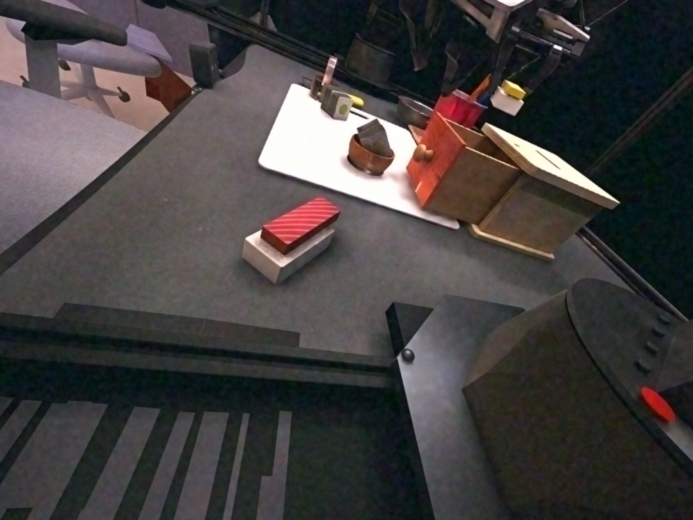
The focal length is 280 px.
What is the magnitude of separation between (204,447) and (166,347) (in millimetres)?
51

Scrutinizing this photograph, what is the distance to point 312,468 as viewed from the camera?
139 mm

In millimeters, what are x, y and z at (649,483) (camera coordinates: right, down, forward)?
(99, 73, 90)

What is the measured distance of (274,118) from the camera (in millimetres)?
422

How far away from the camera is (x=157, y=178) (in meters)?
0.240

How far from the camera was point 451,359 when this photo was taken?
0.581 feet

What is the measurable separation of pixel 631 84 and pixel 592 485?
2.617ft

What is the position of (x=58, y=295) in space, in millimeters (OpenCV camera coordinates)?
(-156, 19, 150)

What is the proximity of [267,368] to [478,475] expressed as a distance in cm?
11.4

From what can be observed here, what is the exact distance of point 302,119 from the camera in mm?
443

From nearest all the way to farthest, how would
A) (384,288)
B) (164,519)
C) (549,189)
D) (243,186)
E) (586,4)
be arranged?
(164,519)
(384,288)
(243,186)
(549,189)
(586,4)

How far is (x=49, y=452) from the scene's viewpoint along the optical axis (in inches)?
4.35

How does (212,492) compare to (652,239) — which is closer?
(212,492)

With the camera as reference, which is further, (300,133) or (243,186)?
(300,133)

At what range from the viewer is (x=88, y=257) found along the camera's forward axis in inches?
6.71

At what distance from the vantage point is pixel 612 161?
55.3 centimetres

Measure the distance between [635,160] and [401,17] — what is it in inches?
25.41
